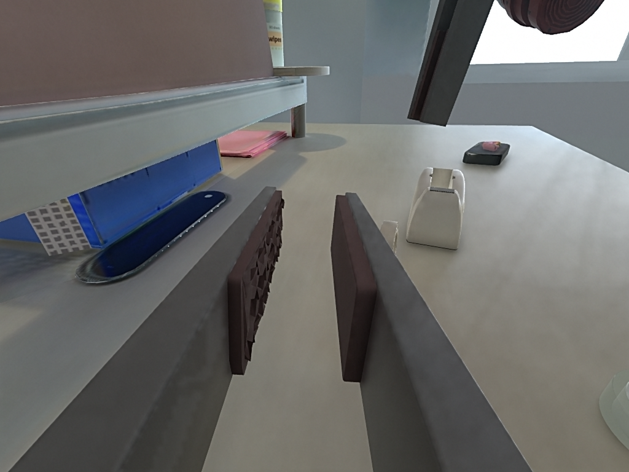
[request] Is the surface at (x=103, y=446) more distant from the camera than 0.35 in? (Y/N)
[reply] Y
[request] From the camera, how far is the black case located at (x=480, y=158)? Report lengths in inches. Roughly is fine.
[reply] 20 in
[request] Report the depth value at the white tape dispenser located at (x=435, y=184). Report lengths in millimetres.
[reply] 356 mm
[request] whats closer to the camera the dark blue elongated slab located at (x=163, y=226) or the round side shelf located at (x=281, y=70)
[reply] The dark blue elongated slab
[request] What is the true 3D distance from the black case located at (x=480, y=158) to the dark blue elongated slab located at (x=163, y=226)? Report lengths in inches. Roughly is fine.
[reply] 20 in
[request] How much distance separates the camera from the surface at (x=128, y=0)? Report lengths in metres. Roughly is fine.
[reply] 0.25 m
